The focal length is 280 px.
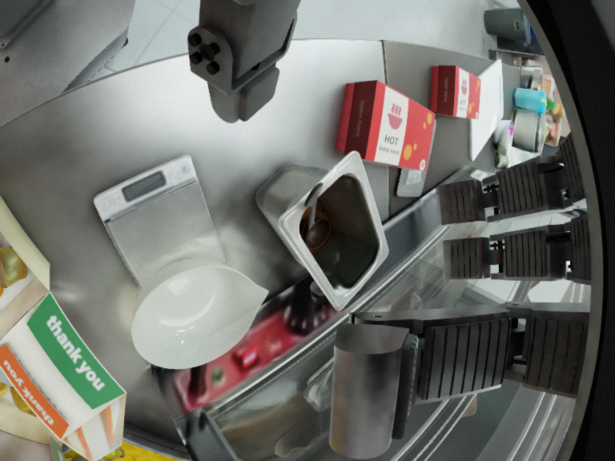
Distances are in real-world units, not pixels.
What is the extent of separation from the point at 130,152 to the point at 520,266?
0.998 ft

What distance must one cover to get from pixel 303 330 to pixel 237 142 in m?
0.24

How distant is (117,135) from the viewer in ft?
0.67

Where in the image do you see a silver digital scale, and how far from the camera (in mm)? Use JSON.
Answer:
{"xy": [147, 237], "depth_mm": 238}

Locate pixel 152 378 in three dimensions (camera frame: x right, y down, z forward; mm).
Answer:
(-219, 209, 311)

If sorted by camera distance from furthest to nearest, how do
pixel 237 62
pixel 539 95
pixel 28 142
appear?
pixel 539 95 → pixel 28 142 → pixel 237 62

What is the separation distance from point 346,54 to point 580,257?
1.218 ft

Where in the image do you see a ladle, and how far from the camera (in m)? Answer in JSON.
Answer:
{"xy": [314, 226], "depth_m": 0.381}

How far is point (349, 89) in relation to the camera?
0.34 meters

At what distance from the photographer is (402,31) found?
4.710ft

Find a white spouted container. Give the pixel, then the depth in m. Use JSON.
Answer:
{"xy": [215, 297], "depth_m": 0.316}

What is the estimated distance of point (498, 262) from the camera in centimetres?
12.4

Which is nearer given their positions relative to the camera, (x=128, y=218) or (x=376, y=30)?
(x=128, y=218)

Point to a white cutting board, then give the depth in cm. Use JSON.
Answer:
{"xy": [488, 110], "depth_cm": 73.0}

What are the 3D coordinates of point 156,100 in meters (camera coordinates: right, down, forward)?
(-0.142, -0.123, 0.215)

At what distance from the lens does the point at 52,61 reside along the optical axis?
31.1 centimetres

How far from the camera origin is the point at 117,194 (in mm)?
211

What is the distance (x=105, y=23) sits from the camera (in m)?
0.35

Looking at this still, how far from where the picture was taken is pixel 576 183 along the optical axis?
0.06 meters

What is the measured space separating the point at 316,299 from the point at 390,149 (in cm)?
22.9

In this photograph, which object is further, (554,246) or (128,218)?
(128,218)

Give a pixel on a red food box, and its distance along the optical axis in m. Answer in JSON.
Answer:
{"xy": [379, 113], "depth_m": 0.326}
